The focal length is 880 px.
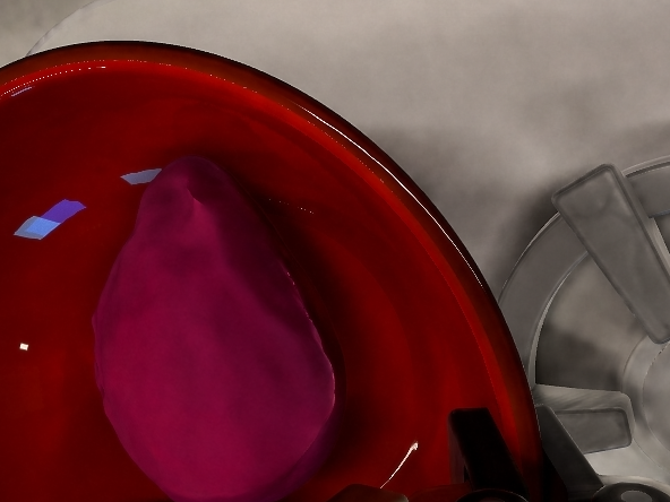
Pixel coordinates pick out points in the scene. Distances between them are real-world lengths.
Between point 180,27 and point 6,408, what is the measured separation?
5.12 inches

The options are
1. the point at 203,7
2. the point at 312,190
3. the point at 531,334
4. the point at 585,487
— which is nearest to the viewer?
the point at 585,487

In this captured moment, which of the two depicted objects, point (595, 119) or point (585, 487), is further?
point (595, 119)

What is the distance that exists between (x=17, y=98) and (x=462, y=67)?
0.422 ft

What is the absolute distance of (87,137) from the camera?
196 mm

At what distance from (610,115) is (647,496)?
0.466 ft

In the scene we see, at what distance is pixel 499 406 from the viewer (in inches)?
5.74

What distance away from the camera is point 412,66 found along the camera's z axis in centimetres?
25.8

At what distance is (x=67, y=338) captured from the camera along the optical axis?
0.764 ft

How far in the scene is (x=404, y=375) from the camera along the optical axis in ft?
0.679

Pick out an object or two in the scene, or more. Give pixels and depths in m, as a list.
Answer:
- plush toy (199,276): 0.178 m

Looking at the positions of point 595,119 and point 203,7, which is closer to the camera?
point 595,119

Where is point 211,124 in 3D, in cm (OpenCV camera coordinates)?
(-2.6, -2.7, 18.9)

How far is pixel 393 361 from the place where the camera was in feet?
0.680

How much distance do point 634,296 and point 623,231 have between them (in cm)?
1.7

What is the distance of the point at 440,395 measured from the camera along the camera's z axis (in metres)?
0.199

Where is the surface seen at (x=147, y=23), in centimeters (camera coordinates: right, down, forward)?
(-6.0, -7.4, 28.9)

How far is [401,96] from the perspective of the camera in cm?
26.2
